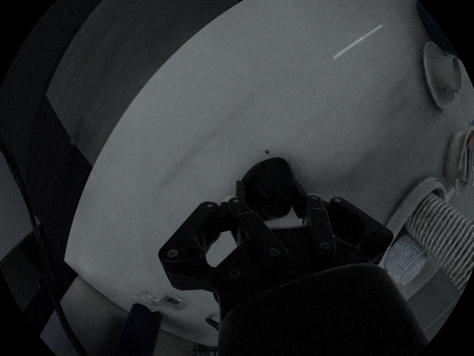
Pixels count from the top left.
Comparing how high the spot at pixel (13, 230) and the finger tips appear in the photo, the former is lower.
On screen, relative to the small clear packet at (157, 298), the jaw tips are higher.
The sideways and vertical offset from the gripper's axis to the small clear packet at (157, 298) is 8 inches left and 10 inches down.
